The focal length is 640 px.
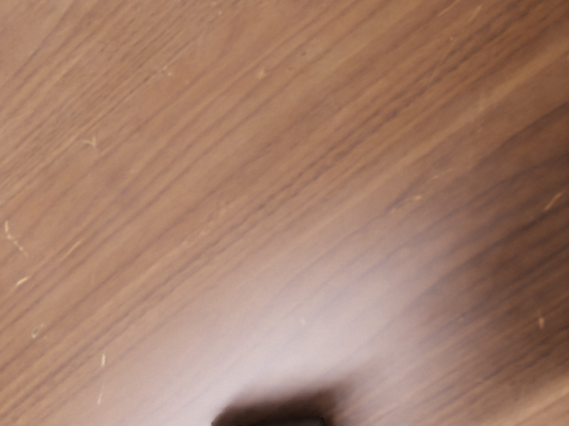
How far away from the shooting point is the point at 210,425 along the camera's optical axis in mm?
279

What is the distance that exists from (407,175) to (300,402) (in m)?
0.104

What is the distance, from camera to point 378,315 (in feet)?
0.857

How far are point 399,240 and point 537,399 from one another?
8.0 centimetres

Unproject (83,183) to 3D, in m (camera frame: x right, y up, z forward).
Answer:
(-0.090, 0.013, 0.288)

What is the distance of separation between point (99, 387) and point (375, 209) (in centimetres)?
14.8

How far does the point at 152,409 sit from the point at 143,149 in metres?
0.115

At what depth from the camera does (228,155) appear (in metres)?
0.273

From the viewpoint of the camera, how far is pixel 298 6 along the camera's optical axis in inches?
10.38

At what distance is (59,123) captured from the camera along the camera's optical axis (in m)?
0.290

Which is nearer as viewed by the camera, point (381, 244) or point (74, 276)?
point (381, 244)

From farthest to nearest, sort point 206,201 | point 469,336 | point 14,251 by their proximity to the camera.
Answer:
point 14,251 → point 206,201 → point 469,336

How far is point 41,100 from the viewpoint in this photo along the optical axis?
0.956ft

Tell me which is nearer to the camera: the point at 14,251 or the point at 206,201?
the point at 206,201

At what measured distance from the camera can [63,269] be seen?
29.2 centimetres

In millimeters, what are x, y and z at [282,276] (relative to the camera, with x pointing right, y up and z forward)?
(-1, -27, 269)

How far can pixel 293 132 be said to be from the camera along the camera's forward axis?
26.6 centimetres

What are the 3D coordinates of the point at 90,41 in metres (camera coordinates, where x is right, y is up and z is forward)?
(-0.086, 0.076, 0.285)

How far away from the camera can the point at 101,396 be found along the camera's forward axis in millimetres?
290

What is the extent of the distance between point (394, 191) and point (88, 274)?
14.1 centimetres

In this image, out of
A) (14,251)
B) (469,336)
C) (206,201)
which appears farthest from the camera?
(14,251)

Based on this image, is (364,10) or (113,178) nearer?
(364,10)

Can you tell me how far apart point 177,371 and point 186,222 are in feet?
0.216
